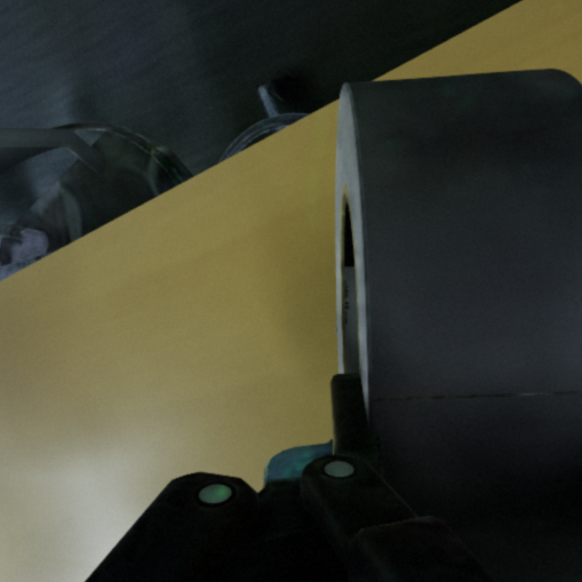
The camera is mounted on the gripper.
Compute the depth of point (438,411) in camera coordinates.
approximately 13.8 centimeters
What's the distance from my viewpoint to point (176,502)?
approximately 11.5 centimeters
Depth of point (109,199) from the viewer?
approximately 107.9 centimeters
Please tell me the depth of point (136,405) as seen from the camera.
approximately 71.8 centimeters
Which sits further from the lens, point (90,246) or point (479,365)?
point (90,246)
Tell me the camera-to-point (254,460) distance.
approximately 64.5 centimeters
